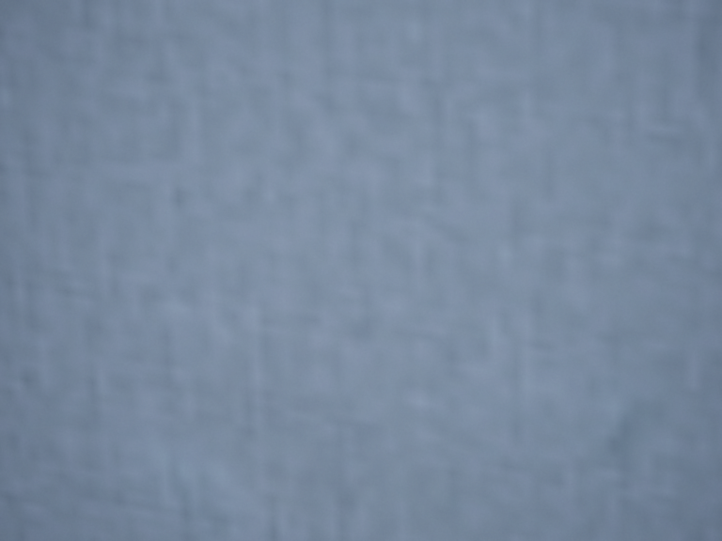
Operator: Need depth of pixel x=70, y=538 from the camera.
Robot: 103.6 centimeters
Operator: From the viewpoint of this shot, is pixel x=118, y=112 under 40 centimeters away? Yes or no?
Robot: No
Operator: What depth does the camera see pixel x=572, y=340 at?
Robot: 92.5 centimeters
